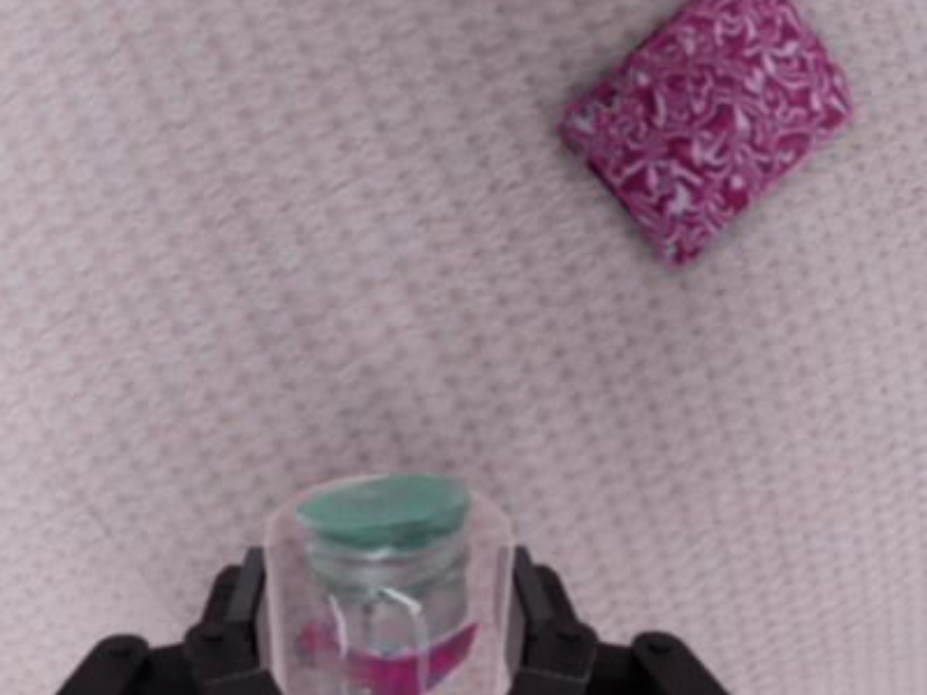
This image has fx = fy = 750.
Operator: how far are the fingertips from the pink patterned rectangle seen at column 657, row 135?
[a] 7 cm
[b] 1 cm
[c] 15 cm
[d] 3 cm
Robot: [c] 15 cm
